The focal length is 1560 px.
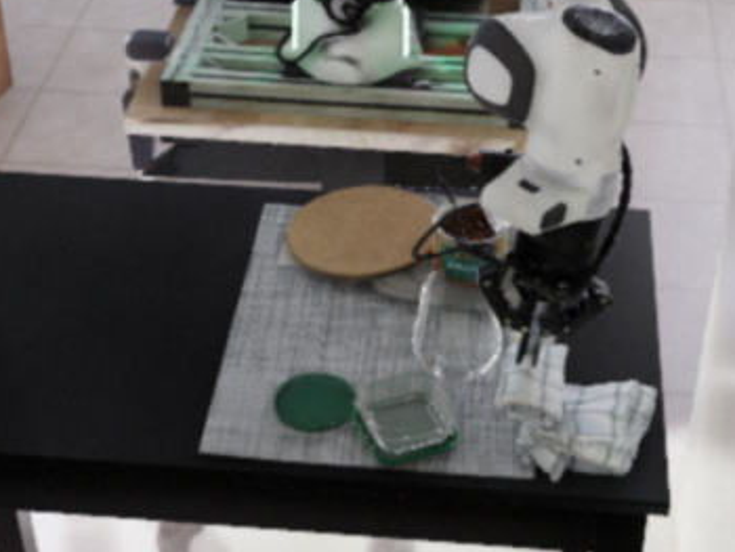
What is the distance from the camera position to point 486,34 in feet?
4.63

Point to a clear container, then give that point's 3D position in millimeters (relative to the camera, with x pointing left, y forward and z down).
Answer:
[404,408], at (-37, 1570, 133)

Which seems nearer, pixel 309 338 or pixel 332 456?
pixel 332 456

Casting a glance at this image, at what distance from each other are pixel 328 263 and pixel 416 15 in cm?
58.9

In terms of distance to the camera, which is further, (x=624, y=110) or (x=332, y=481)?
(x=332, y=481)

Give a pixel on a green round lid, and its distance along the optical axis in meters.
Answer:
(318,412), 1.572 meters

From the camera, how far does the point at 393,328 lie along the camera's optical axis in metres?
1.69

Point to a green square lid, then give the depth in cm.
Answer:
(391,458), 151.3 cm

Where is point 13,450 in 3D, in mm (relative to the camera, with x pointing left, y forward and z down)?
(348, 1536, 172)

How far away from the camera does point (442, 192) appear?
2885 millimetres

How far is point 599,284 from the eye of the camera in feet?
4.88

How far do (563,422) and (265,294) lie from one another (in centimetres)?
40.5

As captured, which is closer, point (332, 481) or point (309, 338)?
point (332, 481)

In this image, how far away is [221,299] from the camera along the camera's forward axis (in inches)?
68.20

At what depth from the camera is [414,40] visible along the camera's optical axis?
213.6 cm

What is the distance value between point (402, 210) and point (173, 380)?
37.3 centimetres

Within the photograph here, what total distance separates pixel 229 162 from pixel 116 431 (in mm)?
647

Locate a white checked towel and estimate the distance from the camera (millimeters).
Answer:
(551, 441), 1474 millimeters

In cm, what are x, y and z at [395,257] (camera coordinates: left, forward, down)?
(-3.2, 175.7, -2.1)

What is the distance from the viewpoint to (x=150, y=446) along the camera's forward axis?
1540mm

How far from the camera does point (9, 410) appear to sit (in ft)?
5.20

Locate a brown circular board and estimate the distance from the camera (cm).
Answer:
[391,217], 182.4 cm
